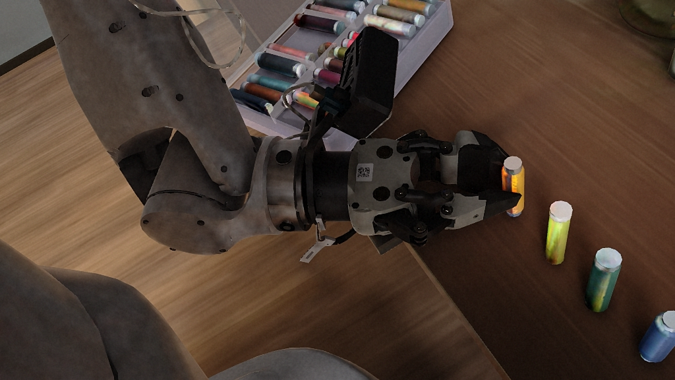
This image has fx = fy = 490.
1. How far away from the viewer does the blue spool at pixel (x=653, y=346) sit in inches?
11.5
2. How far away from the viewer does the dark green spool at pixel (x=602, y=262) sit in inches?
11.8
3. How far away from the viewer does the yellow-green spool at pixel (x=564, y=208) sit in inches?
12.9
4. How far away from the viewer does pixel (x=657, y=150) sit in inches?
15.7
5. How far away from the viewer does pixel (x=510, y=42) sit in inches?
20.3
